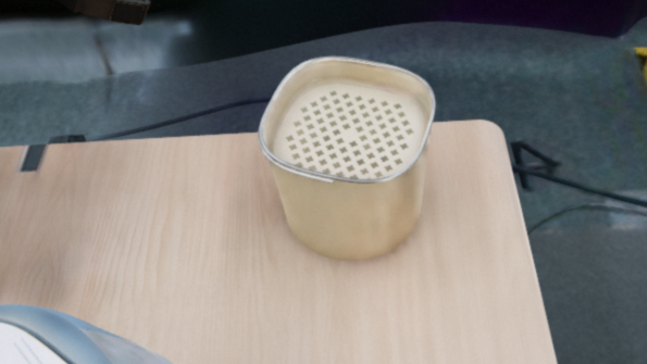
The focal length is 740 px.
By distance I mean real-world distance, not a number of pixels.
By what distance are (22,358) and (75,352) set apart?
2.5 cm

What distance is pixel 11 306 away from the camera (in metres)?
0.403

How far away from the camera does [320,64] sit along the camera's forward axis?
691 mm

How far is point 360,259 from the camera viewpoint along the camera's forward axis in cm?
69.4

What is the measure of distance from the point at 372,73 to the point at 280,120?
3.84 inches

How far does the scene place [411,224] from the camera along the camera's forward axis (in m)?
0.698

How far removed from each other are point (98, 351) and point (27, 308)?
0.050m

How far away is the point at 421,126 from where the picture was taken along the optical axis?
0.662m

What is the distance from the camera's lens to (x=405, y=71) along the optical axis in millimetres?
671

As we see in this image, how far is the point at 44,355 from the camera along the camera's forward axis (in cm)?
37.4

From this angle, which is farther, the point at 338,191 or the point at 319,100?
the point at 319,100

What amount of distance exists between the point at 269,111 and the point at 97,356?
0.319m

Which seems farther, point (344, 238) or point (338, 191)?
point (344, 238)

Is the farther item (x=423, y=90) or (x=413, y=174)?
(x=423, y=90)

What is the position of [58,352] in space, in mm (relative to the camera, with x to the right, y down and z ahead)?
(-136, 88, 385)

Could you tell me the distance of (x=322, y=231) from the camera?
2.195 ft

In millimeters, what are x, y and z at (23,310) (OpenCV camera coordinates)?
(-160, 69, 400)
